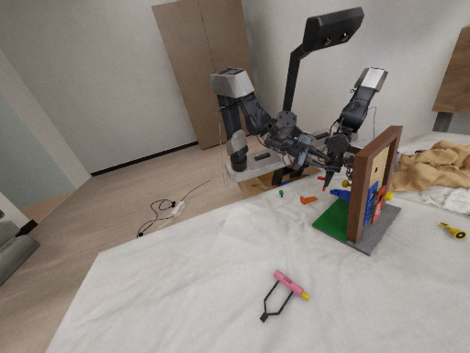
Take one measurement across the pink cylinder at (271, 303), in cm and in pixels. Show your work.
True size ≈ 12.4 cm
Edge pixels: (260, 319), (291, 279)
Size in pixels = √((291 − 260)² + (319 − 279)²) = 51 px
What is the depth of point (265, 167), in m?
0.891
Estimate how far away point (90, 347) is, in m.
0.461
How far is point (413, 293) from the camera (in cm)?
39.9
